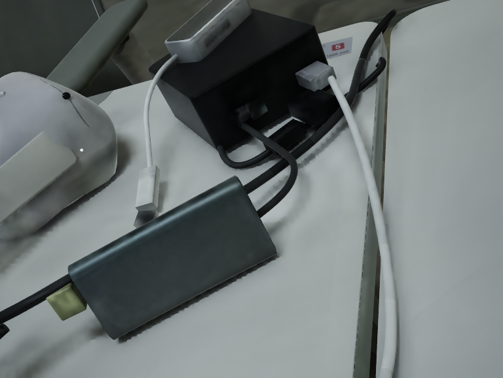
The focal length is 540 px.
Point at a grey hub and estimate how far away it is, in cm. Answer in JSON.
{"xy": [223, 228], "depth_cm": 29.3}
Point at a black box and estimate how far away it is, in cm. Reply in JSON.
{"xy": [263, 83], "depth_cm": 39.3}
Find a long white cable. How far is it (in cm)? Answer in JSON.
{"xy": [346, 111], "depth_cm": 34.8}
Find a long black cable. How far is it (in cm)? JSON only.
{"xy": [368, 43], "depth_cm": 43.5}
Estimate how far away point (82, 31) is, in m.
1.15
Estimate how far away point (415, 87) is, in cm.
38.0
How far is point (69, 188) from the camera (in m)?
0.43
